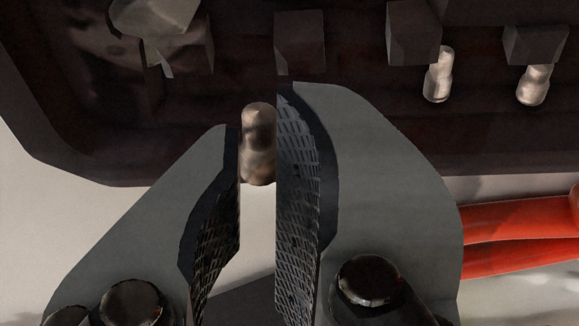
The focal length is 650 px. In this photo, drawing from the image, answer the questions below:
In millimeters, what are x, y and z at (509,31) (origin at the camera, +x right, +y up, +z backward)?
(54, 32, -160)

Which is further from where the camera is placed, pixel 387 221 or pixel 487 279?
pixel 487 279

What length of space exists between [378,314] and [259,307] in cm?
26.8

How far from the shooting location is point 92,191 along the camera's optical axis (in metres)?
0.28

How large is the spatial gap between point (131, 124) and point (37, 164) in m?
0.10

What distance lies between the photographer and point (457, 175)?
0.627 ft

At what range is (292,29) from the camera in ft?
0.52

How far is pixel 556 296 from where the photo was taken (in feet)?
1.27

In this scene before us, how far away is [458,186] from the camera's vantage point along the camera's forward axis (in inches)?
11.11

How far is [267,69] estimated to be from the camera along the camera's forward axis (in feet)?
0.58

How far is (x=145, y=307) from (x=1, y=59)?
9.3 cm

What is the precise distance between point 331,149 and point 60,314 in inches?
1.71

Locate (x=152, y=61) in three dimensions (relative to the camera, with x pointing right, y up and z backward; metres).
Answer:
(-0.035, 0.026, -0.166)

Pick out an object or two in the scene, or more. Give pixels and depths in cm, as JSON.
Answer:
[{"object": "stepped metal cylinder", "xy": [440, 90], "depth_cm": 17.2}]

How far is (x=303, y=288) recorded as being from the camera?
0.12 meters

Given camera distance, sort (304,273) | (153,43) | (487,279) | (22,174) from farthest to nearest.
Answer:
(487,279) > (22,174) > (153,43) > (304,273)

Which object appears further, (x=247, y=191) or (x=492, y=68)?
(x=247, y=191)

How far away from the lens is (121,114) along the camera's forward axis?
18.1 cm
